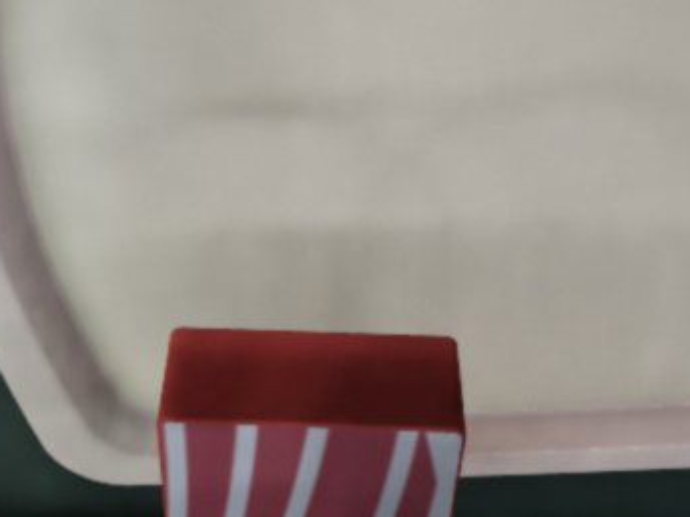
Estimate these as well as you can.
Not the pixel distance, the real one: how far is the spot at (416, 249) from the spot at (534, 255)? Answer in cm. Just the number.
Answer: 2.4
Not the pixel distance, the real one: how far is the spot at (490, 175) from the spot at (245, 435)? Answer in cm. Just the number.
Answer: 13.6
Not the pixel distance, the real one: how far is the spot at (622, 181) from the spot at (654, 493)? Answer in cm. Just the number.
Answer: 10.0
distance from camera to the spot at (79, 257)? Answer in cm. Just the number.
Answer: 23.6
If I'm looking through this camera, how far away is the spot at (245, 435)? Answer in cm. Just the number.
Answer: 9.4
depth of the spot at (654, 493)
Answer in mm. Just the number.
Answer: 288
